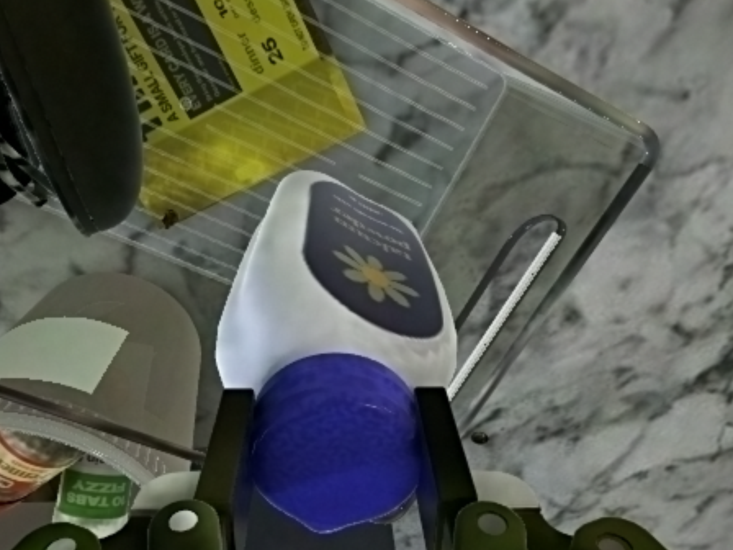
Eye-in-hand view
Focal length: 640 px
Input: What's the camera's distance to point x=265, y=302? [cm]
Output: 15.5cm
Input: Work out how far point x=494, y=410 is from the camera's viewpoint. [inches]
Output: 14.3in
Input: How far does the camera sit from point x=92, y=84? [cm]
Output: 17.5cm
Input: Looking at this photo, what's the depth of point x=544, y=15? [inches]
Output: 11.0in
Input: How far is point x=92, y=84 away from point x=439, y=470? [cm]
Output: 13.8cm
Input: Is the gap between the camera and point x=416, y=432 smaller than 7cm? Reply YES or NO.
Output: NO
